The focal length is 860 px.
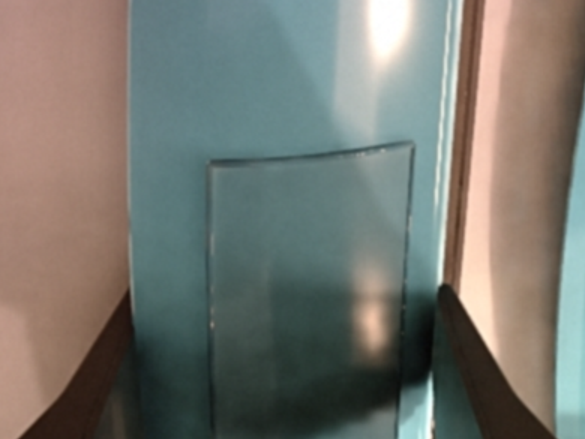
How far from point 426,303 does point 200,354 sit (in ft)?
0.12

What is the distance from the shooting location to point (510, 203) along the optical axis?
29.8cm

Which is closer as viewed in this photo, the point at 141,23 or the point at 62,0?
the point at 141,23

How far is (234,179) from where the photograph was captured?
11.8 centimetres

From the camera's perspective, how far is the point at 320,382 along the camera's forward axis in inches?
5.41

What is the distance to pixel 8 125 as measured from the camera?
14.6cm

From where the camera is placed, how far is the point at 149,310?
0.429 feet

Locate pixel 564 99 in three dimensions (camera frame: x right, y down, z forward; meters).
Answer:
(0.089, -0.039, 0.276)

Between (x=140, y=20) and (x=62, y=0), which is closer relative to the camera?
(x=140, y=20)

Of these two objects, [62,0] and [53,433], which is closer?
[53,433]

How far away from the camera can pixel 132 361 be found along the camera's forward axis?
132 millimetres

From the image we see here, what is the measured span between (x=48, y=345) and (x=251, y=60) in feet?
0.28

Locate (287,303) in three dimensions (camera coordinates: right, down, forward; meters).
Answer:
(-0.001, 0.012, 0.129)

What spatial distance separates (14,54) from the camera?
0.14 meters

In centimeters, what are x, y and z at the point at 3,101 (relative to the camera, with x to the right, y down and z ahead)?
(-4.8, -2.0, 14.4)

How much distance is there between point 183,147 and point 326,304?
0.03 m

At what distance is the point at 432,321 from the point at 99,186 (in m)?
0.06

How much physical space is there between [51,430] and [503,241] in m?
0.22

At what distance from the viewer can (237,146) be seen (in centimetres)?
11.6

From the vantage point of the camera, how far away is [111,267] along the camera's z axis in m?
0.16
